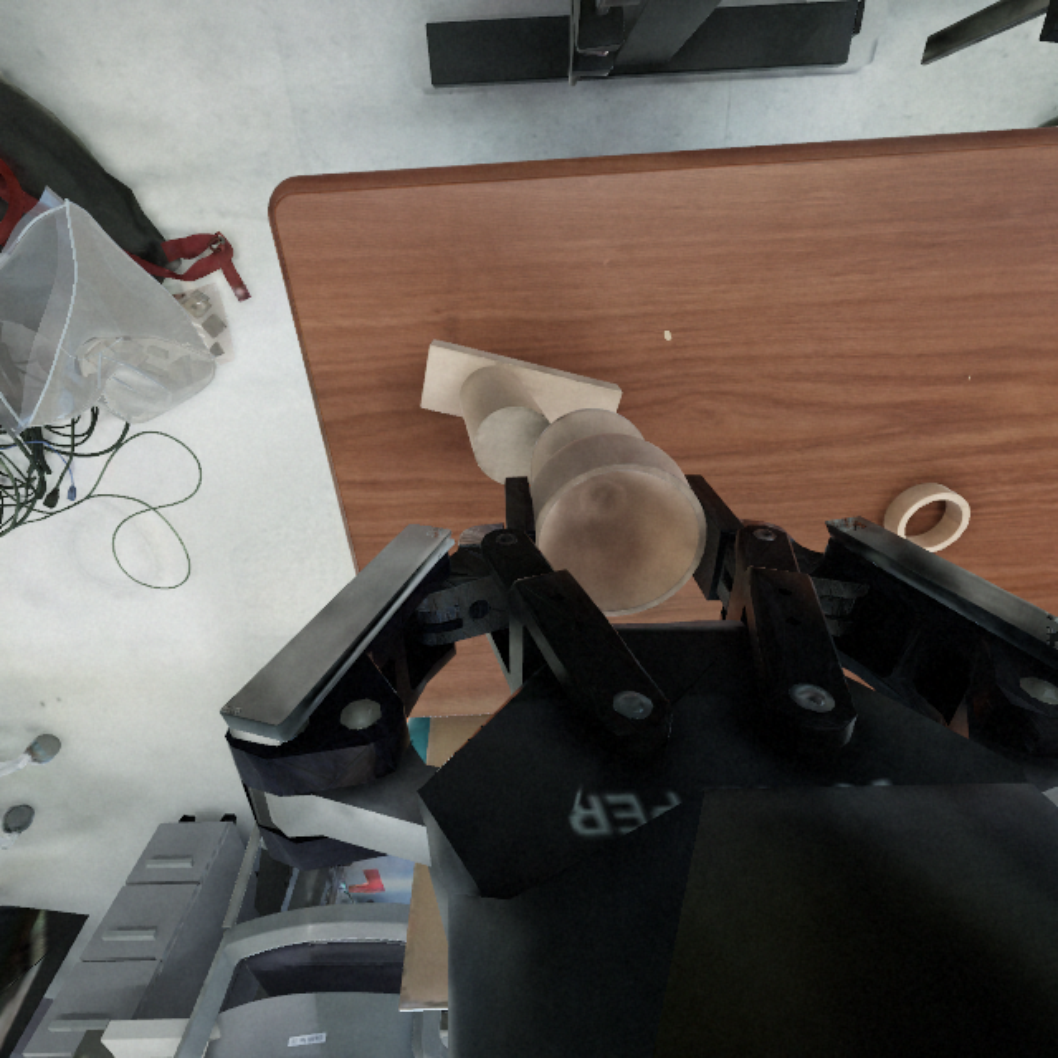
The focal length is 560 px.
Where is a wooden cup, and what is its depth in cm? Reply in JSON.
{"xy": [624, 503], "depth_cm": 17.0}
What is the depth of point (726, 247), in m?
0.267
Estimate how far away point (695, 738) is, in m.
0.079
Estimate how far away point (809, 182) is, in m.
0.255
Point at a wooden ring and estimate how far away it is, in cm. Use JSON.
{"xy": [961, 519], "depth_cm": 32.5}
